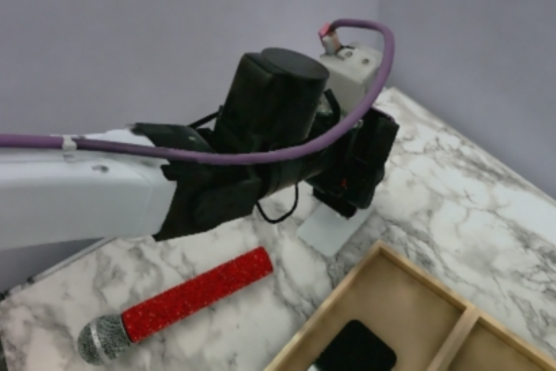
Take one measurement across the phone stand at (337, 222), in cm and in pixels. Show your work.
Actual size ≈ 6.8 cm
Edges: (318, 206), (352, 235)
Apparent size = sqrt((352 - 318)^2 + (235 - 206)^2) = 45 px
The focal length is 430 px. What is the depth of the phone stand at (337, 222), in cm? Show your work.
Distance = focal length * actual size / apparent size = 430 * 6.8 / 45 = 65.0 cm
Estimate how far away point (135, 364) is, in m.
0.501
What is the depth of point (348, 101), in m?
0.407
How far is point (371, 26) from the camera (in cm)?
33.0
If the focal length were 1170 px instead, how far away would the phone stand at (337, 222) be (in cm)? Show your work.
Distance = focal length * actual size / apparent size = 1170 * 6.8 / 45 = 176.8 cm
